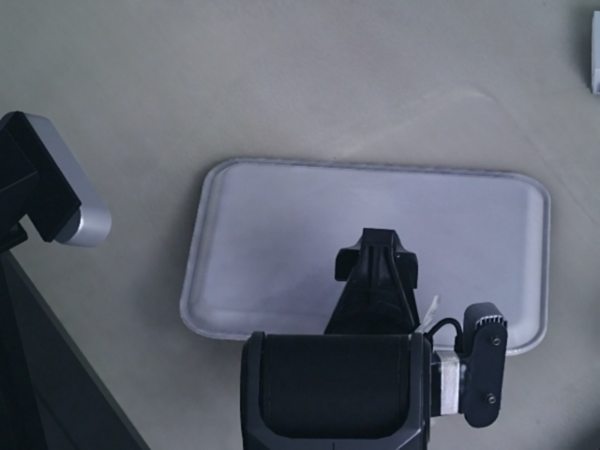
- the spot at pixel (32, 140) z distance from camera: 1.26 m
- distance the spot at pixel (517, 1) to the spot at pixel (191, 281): 0.39 m
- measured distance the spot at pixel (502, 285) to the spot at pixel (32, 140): 0.54 m
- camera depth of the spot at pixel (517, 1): 1.92 m
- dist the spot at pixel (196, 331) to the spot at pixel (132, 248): 0.13 m
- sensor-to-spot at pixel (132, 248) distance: 1.80 m
